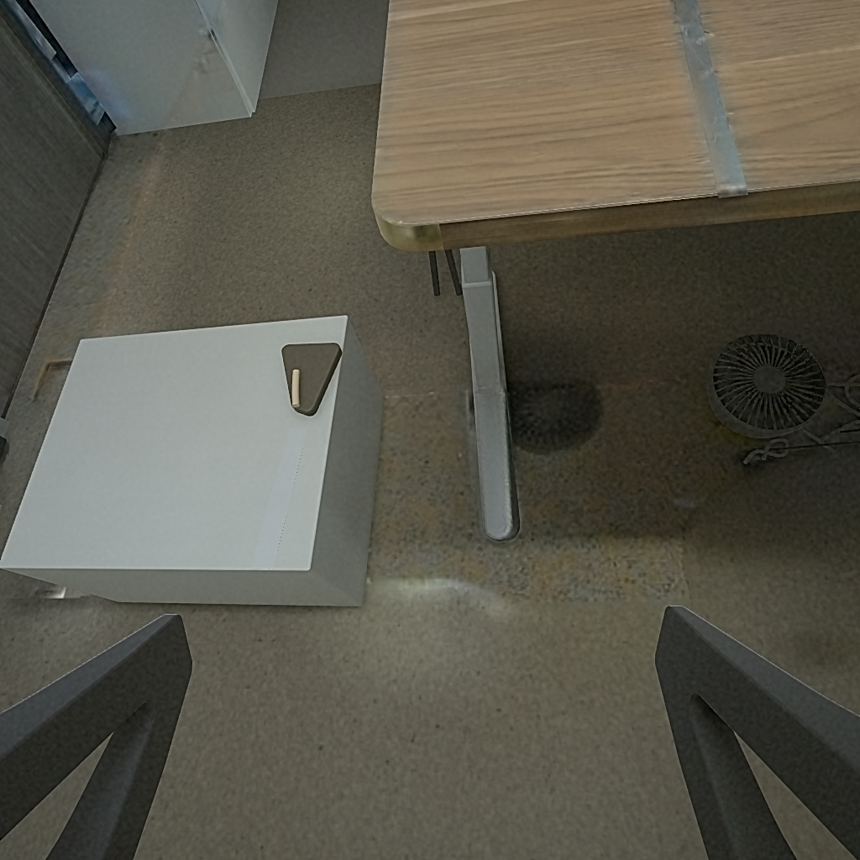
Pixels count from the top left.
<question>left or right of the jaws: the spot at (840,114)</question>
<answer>Should be right.</answer>
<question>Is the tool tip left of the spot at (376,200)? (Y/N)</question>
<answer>N</answer>
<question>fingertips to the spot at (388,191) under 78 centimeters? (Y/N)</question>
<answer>Y</answer>
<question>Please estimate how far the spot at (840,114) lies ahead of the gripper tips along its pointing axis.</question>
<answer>The spot at (840,114): 31.6 centimeters.</answer>
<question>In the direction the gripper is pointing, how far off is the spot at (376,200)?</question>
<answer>Something like 31.9 centimeters.</answer>
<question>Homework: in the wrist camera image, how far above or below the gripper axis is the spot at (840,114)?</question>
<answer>Moving 10.2 centimeters up aligns it.</answer>
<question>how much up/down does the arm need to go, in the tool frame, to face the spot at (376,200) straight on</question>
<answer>Target offset 5.4 centimeters up.</answer>
